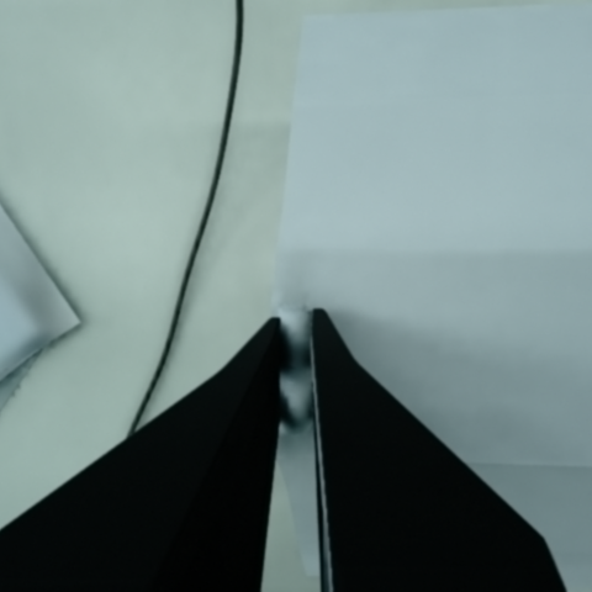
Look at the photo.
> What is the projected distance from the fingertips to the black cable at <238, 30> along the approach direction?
about 0.174 m
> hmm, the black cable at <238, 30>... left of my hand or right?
left
